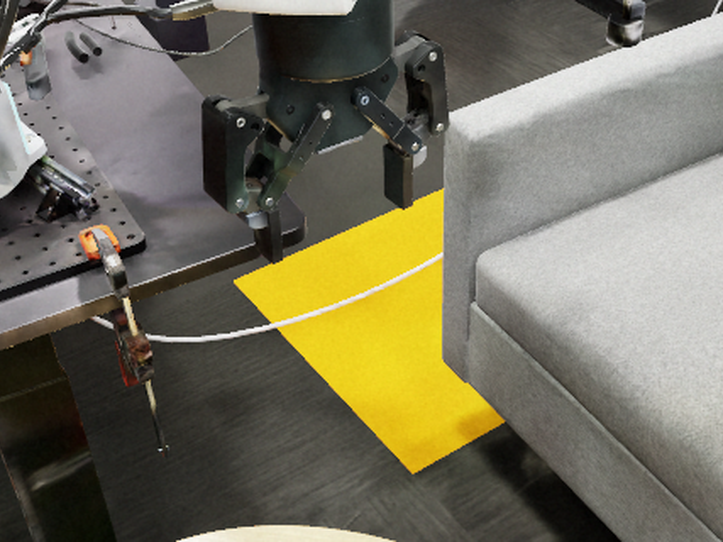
How far apart are the spot at (x=171, y=351) and the spot at (x=607, y=146) in real space, point to point? In metres, please. Leave out the unit. -> 0.90
Farther one, the spot at (x=231, y=237) or the spot at (x=68, y=351)? -> spot at (x=68, y=351)
Need depth of the spot at (x=397, y=309) from the camera. In metres, please. Leave out the unit. -> 2.10
Which is closer to the camera if you compare the spot at (x=283, y=320) and the spot at (x=5, y=188)? -> spot at (x=5, y=188)
Need depth of the spot at (x=607, y=146) from the camera. In metres, please. Leave out the unit. -> 1.59
Could you estimate how far the spot at (x=171, y=351) is from the camera? In metres, please. Leave out the unit. -> 2.03
So how far is the spot at (x=231, y=237) from the spot at (x=283, y=320)? In metres, please. Leave out the unit. -> 1.03
